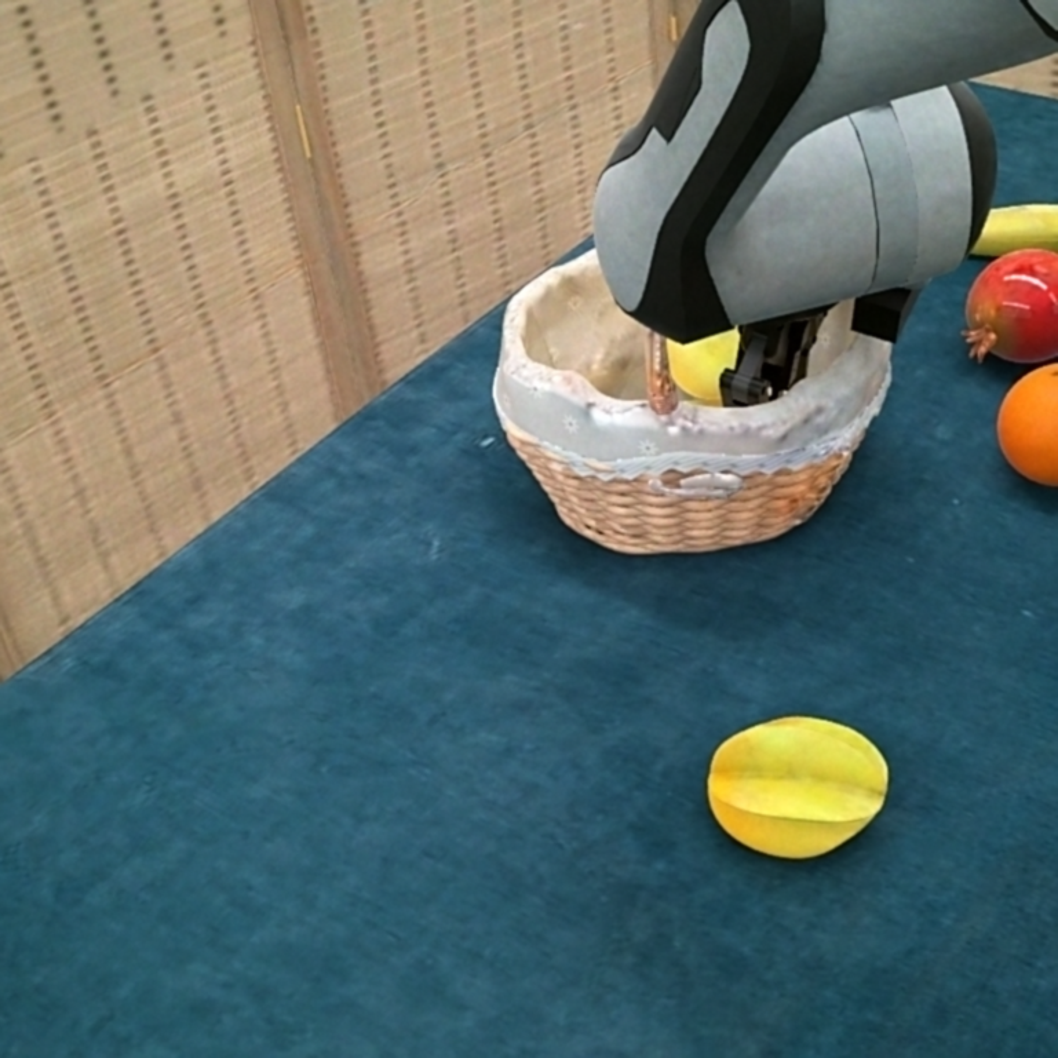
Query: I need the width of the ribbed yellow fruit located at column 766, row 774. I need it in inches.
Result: In reality, the ribbed yellow fruit located at column 766, row 774 is 3.4 inches wide.
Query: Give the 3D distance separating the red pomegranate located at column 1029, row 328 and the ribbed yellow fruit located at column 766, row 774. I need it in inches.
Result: The distance from the red pomegranate located at column 1029, row 328 to the ribbed yellow fruit located at column 766, row 774 is 16.9 inches.
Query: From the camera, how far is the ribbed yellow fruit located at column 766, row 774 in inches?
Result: The camera is separated from the ribbed yellow fruit located at column 766, row 774 by 31.6 inches.
